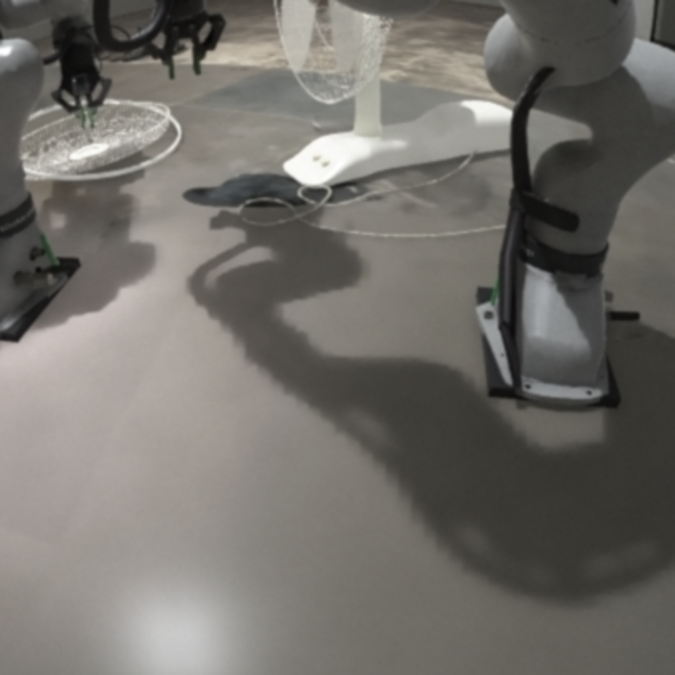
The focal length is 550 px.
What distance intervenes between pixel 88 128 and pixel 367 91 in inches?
21.98

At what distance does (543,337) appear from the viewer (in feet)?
1.963

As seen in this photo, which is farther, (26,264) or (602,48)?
(26,264)

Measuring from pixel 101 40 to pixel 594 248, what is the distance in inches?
25.41

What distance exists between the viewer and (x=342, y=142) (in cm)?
107.9

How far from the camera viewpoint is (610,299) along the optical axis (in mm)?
655

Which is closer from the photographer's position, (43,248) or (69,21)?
(43,248)

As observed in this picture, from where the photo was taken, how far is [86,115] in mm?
988

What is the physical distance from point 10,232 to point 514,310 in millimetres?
689

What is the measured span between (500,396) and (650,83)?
1.247 ft

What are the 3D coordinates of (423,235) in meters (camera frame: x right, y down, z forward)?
(0.147, -0.170, 0.906)

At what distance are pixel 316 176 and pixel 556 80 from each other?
25.98 inches

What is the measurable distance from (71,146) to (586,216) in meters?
1.310

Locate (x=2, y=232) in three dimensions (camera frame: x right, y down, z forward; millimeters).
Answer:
(-478, -155, 674)

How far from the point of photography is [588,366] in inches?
23.68

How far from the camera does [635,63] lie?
0.441 meters

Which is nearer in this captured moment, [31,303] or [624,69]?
[624,69]

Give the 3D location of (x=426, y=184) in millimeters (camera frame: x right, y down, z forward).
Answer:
(186, -306, 1072)

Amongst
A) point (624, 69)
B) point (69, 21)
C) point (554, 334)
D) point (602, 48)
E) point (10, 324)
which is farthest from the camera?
point (69, 21)

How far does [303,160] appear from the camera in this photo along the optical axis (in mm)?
1096

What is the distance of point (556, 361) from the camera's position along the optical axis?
60.0cm

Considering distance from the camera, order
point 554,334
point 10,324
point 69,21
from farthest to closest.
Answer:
1. point 69,21
2. point 10,324
3. point 554,334

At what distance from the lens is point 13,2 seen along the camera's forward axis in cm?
77.8
